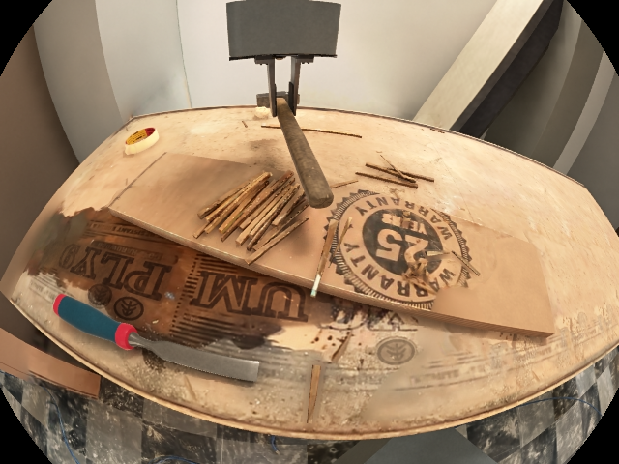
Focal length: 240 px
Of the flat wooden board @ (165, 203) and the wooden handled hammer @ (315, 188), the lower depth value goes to the wooden handled hammer.
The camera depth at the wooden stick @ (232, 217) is 26.8 centimetres.
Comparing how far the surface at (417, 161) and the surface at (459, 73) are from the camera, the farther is the surface at (459, 73).
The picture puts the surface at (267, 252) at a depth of 24.7 centimetres.
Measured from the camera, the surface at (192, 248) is 26.7 centimetres away.
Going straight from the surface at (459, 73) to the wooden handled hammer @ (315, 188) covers 119.2 centimetres.
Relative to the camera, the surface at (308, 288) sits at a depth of 24.3 centimetres.
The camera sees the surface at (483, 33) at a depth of 65.0 centimetres.
